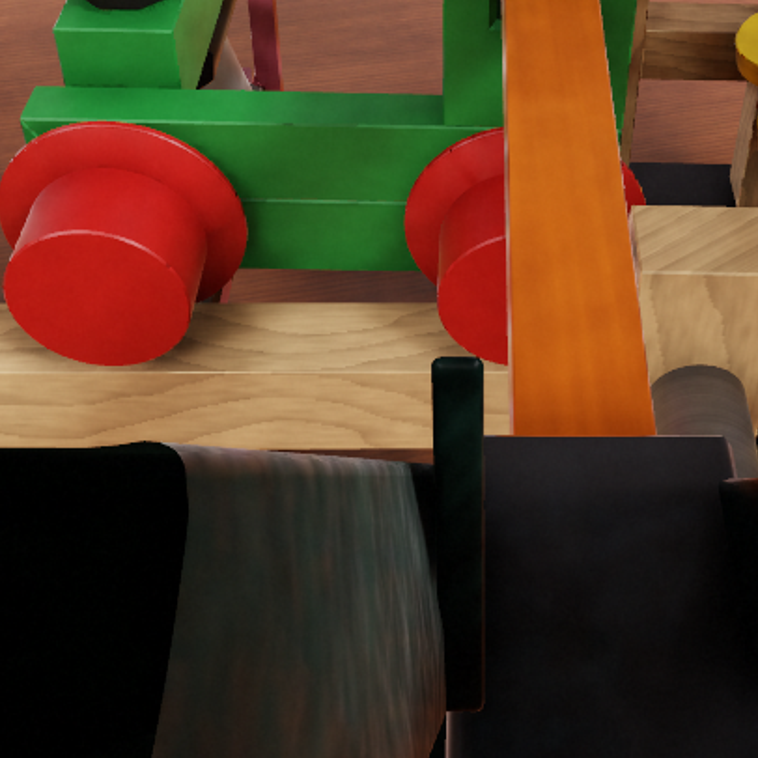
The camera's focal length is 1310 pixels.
How far is the wheelset near [103, 295] displaced sideways from the gripper fingers? I need it in cm. Use a full sentence.
The sideways correction needed to align the end effector with the wheelset near [103, 295] is 5.6 cm to the left.
From the fingertips, how far forward (along the gripper axis) is the wheelset near [103, 295]? I need it in cm. Use a full sentence.
Ignoring sideways offset, the wheelset near [103, 295] is ahead of the fingertips along the gripper's axis by 8.0 cm.
up or down, end-effector frame, gripper line to the wheelset near [103, 295], how far
I need it in cm. Use a full sentence.
Measured in the wrist cam image, the wheelset near [103, 295]'s vertical distance from the end effector's aim line is 0.1 cm up.
